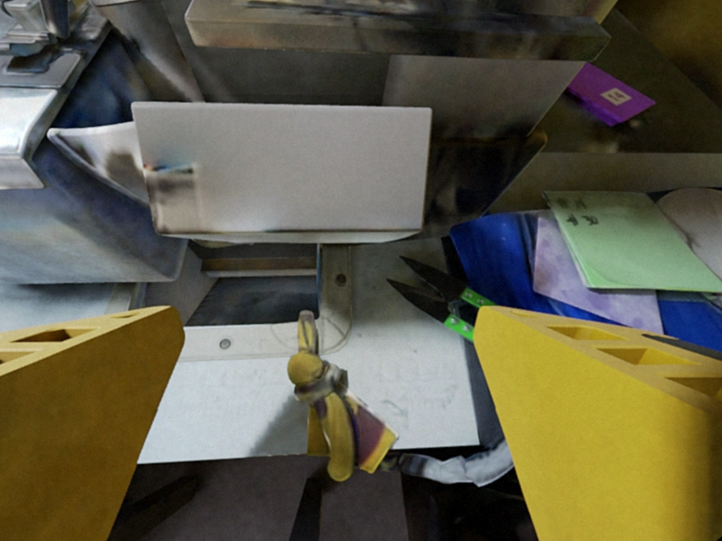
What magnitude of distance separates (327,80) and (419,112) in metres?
0.069

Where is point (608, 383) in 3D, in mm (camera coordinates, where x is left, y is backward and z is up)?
(-39, -47, -18)

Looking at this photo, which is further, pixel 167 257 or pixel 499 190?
pixel 499 190

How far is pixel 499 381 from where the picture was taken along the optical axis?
0.079 meters

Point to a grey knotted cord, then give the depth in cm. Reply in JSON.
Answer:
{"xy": [493, 462], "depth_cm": 12.2}

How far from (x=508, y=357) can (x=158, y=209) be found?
0.101 m

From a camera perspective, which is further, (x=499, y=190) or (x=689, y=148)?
(x=689, y=148)

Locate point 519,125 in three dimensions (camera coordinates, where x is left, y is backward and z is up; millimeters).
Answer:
(-70, -124, 67)

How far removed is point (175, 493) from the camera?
58.3 cm

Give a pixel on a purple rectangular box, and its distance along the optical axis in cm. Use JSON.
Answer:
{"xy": [593, 91], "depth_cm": 24.5}

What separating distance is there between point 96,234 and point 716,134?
45.3 cm

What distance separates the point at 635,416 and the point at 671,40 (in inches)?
21.04

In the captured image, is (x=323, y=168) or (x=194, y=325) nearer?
(x=323, y=168)

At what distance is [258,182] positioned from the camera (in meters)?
0.069

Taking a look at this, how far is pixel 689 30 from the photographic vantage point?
1.051 feet

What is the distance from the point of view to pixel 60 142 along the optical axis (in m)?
0.071

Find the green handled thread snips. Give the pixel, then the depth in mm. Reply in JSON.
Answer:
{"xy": [457, 291], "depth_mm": 157}

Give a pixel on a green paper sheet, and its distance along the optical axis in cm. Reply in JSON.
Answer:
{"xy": [600, 246], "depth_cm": 16.4}

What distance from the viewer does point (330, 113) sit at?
0.066m

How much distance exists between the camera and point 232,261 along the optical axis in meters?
0.220

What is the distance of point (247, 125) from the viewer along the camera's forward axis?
0.065 m
